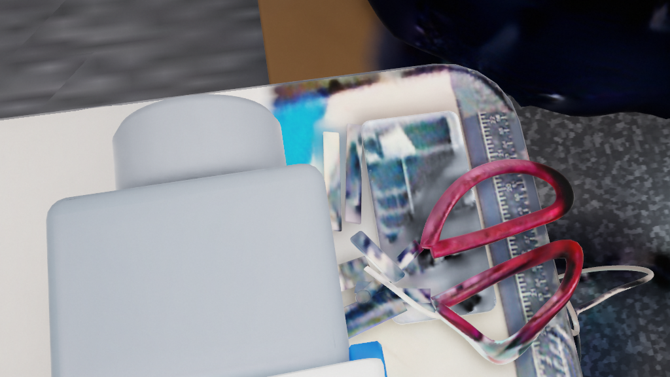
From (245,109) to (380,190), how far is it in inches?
8.79

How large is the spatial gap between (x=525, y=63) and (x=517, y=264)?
509mm

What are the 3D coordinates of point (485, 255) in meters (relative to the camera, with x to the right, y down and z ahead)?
(0.102, 0.045, 0.543)

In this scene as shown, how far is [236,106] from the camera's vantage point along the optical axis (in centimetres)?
34.4

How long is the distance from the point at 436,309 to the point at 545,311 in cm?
7.1

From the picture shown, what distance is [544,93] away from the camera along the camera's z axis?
1005mm

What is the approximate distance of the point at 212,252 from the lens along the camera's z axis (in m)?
0.306

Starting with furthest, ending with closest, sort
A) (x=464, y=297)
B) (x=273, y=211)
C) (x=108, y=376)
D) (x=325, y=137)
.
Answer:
(x=325, y=137) > (x=464, y=297) > (x=273, y=211) > (x=108, y=376)

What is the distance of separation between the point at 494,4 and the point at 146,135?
2.317 feet

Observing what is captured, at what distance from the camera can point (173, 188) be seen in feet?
1.035

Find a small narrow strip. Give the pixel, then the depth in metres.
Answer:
[354,137], 0.573 metres

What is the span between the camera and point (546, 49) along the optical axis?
0.969 meters

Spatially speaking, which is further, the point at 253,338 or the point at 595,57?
the point at 595,57

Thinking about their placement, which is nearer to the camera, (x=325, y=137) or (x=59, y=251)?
(x=59, y=251)

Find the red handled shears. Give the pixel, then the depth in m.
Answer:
[540, 254], 0.530 m

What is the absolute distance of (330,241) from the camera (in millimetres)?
313

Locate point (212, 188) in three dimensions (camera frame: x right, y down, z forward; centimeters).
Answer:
(-4.8, 0.0, 31.5)

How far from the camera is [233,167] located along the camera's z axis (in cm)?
33.4

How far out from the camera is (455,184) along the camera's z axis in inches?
21.44
